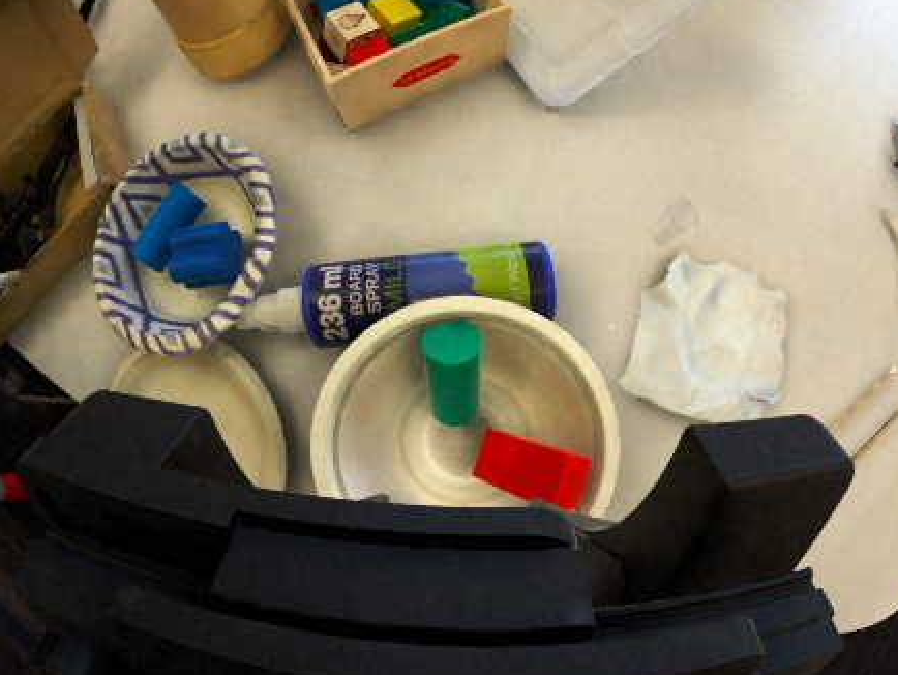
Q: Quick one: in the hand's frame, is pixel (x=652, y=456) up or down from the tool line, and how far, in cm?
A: Down: 8.9 centimetres
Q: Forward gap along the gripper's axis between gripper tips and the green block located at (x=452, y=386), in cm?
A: 8.9 centimetres
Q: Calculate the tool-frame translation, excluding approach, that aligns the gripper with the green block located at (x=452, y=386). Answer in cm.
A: Left: 0.6 centimetres / down: 1.3 centimetres
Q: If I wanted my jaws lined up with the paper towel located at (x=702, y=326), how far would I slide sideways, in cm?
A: Right: 15.5 centimetres
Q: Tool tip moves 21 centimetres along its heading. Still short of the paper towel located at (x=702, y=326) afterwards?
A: No
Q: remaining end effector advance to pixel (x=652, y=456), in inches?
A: 4.3 inches
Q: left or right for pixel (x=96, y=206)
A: Left
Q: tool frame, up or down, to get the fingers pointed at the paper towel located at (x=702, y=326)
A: Down
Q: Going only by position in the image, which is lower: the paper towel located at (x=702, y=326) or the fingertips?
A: The fingertips
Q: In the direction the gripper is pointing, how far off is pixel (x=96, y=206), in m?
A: 0.162 metres
